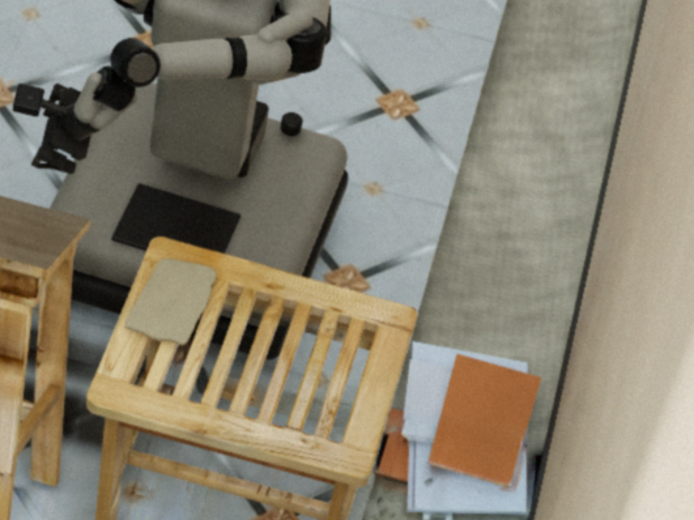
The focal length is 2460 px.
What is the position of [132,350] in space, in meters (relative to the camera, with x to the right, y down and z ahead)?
(-0.349, 0.148, 4.005)

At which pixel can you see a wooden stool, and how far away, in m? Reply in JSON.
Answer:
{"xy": [340, 469], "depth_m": 3.905}

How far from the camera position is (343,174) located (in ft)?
15.532

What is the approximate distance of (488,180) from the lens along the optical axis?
16.441 feet

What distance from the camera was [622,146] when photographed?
4.571 m

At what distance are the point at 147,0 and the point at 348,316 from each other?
63.6 centimetres

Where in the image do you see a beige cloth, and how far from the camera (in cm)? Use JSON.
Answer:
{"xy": [178, 295], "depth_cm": 408.0}

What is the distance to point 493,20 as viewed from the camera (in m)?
5.241

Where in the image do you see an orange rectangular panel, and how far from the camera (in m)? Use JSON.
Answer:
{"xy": [495, 412], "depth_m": 4.491}

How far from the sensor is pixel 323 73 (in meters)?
5.057

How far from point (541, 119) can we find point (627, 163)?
88.9 cm

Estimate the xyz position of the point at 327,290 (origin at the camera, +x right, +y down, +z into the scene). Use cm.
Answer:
(-3.3, 5.2, 414.1)

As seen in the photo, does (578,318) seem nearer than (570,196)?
Yes

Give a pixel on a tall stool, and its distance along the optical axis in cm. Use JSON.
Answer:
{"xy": [29, 269], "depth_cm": 386.1}

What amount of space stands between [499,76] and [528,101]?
0.305 ft

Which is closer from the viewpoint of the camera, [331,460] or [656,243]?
[656,243]

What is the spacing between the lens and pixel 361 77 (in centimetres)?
506.6

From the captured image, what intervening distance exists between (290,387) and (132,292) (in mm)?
515

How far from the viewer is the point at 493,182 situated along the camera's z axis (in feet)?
16.436

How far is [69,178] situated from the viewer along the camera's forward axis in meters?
4.515
